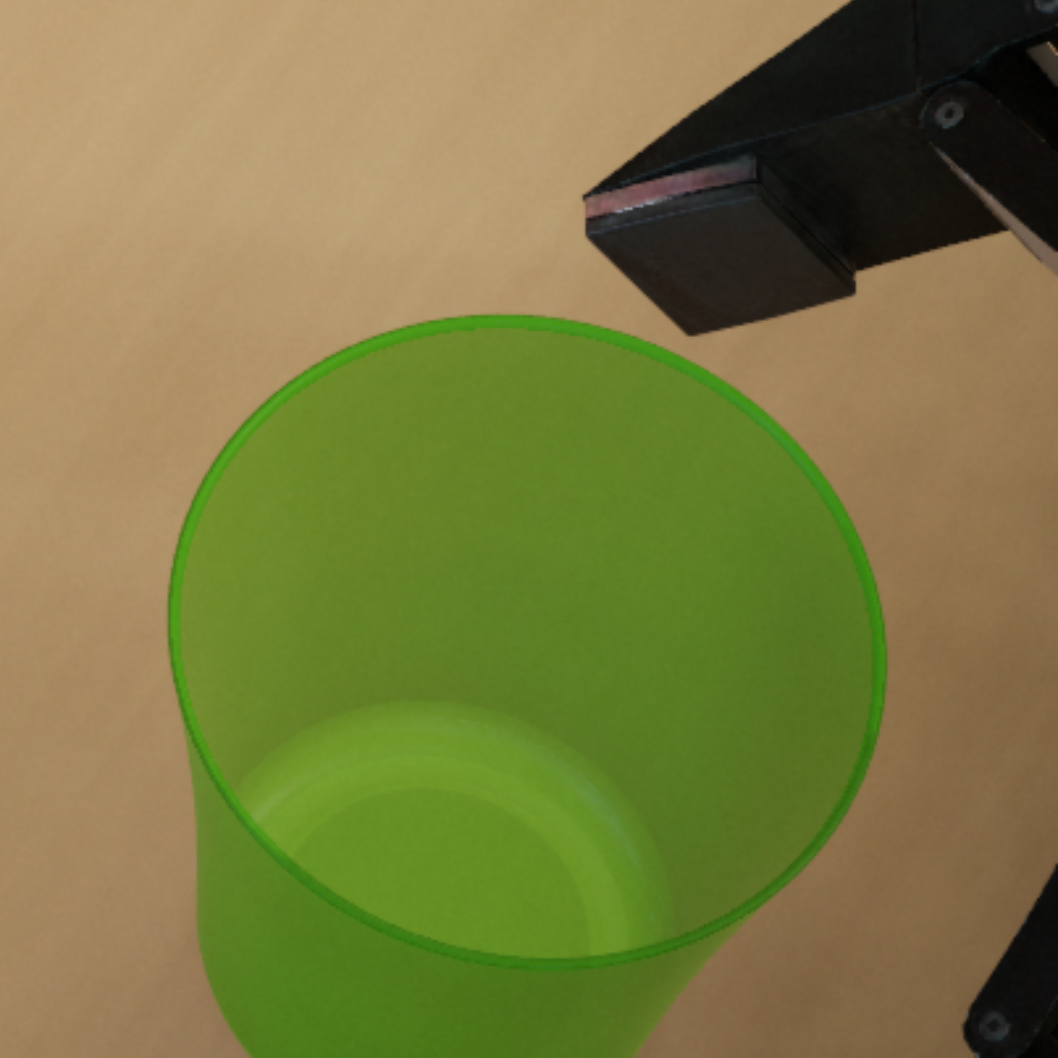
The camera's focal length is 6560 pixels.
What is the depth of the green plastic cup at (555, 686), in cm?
72.8
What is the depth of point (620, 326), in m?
0.809
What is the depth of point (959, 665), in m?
0.792
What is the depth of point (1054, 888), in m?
0.655
